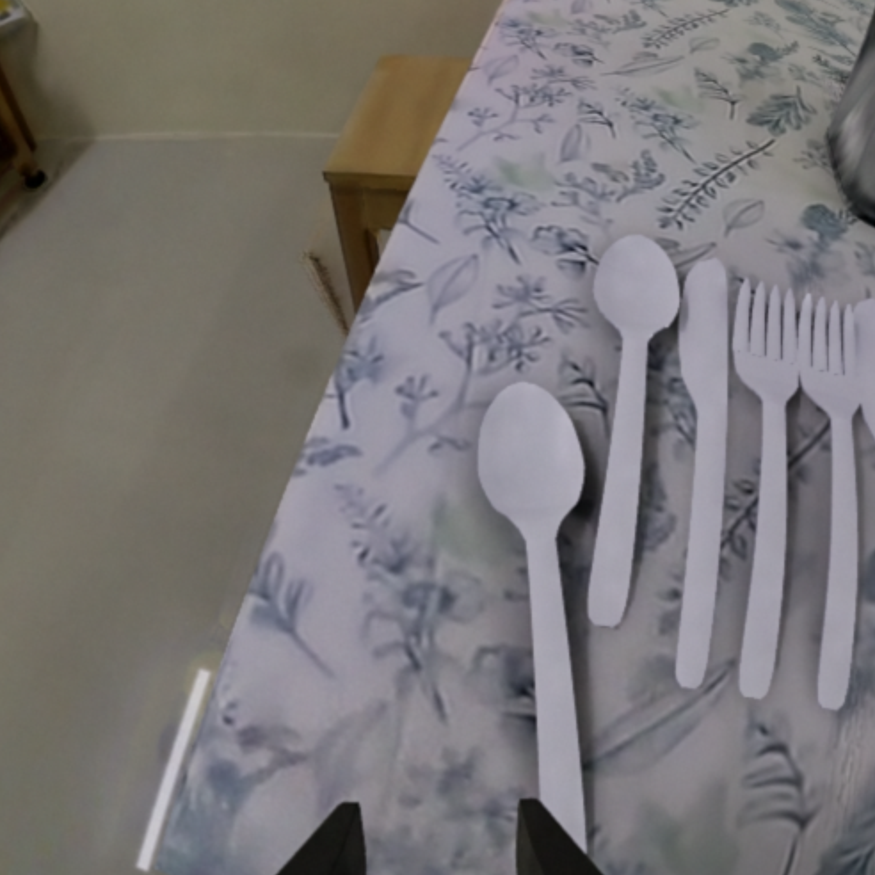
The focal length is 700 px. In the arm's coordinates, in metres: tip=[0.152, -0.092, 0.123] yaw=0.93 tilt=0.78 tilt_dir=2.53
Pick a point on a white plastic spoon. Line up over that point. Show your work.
White plastic spoon: pixel (530, 491)
Where the gripper would land: (452, 826)
Gap right in the image ≈ 0.026 m
Gap up in the image ≈ 0.097 m
Image right, in the arm's axes = (cos(yaw), sin(yaw)) = (cos(0.93), sin(0.93)) = (0.598, 0.802)
Image up, in the arm's axes = (-sin(yaw), cos(yaw)) = (-0.802, 0.598)
Move = gap right · image right + gap up · image up = 0.026 · (0.598, 0.802) + 0.097 · (-0.802, 0.598) = (-0.062, 0.079) m
New position = tip + move = (0.152, -0.092) + (-0.062, 0.079) = (0.090, -0.013) m
Length of the move = √((-0.062)² + 0.079²) = 0.100 m
Lined up before the move (within 0.02 m)? 0.100 ≥ 0.02, so no
